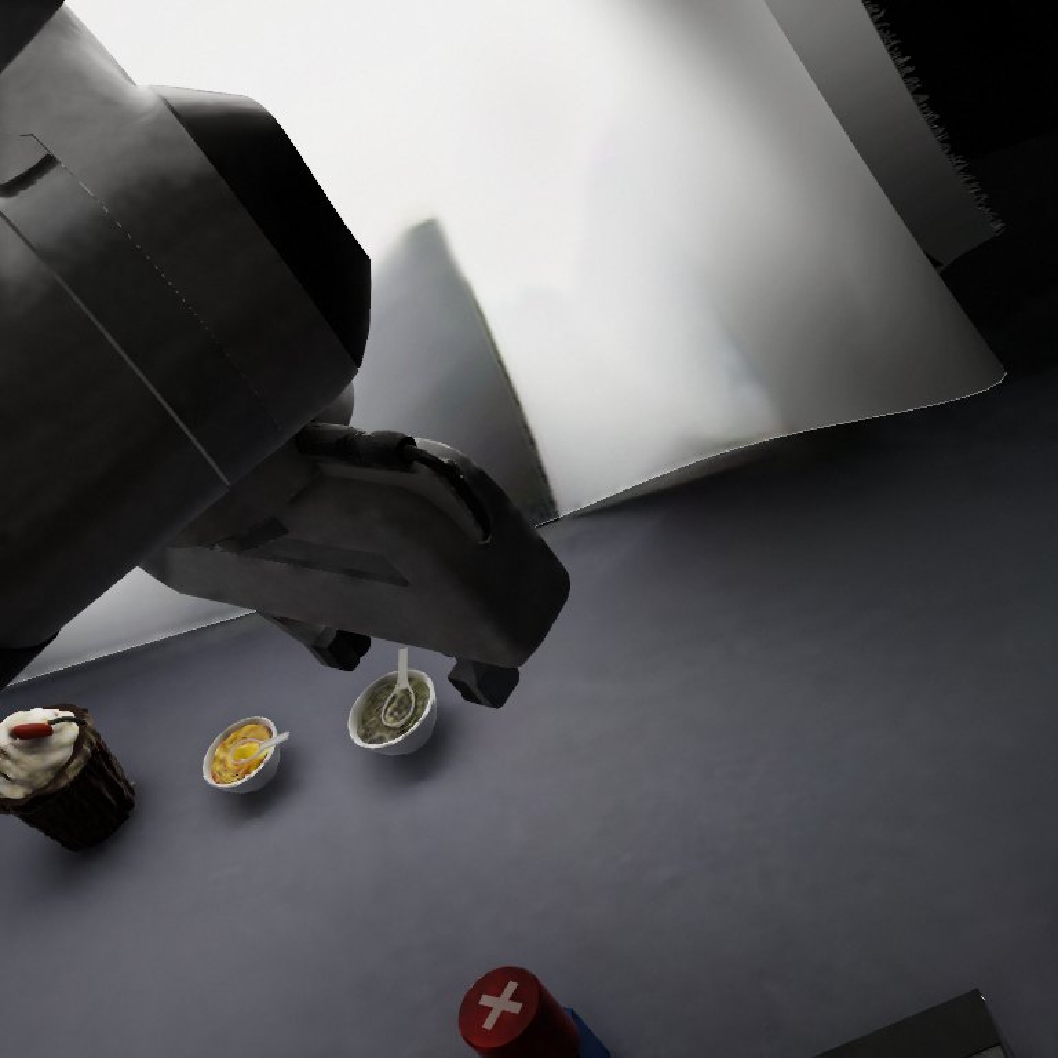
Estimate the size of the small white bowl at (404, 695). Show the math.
Real span: about 4.1 cm
Edge pixels: (367, 748), (429, 677)
Span in the image = sqrt((429 - 367)^2 + (748 - 677)^2) = 94 px
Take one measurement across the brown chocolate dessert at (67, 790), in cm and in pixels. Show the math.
Real span: about 6.8 cm
Edge pixels: (67, 704), (67, 848)
Span in the image = 848 - 704 = 144 px
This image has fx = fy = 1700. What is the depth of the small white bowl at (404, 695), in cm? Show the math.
Depth = focal length * real span / span in the image = 1700 * 4.1 / 94 = 74.1 cm
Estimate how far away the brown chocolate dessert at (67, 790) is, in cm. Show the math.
Depth = focal length * real span / span in the image = 1700 * 6.8 / 144 = 80.3 cm
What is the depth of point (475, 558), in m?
0.525
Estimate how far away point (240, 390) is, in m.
0.418
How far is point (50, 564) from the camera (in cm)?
41.1
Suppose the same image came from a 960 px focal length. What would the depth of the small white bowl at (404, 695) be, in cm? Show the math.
Depth = focal length * real span / span in the image = 960 * 4.1 / 94 = 41.9 cm
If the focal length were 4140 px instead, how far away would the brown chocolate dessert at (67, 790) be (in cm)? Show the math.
Depth = focal length * real span / span in the image = 4140 * 6.8 / 144 = 195.5 cm
